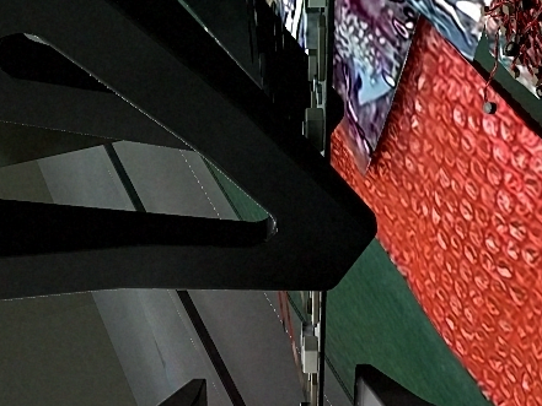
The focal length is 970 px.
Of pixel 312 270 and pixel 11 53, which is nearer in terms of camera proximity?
pixel 312 270

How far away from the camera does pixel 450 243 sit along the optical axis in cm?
43.8

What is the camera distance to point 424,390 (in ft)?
1.684

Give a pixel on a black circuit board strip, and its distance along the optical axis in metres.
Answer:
(317, 123), 0.141 metres

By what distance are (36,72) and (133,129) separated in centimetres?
2.0

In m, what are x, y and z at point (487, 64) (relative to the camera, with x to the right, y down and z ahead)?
(0.086, -0.055, 0.388)

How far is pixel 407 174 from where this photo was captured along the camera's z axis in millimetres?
469

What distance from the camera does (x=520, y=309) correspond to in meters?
0.401

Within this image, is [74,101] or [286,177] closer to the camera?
[286,177]

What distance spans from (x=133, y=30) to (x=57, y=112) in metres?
0.071

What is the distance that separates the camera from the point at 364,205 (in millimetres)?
142

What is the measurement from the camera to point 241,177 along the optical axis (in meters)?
0.132

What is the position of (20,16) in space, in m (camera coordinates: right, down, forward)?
(-0.027, -0.020, 0.107)

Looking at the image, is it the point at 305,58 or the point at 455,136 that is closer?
the point at 305,58

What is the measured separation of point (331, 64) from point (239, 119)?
1.5cm

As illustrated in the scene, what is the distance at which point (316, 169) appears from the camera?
134 mm

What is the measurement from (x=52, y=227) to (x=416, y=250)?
0.359 m

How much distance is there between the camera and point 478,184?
0.404 meters
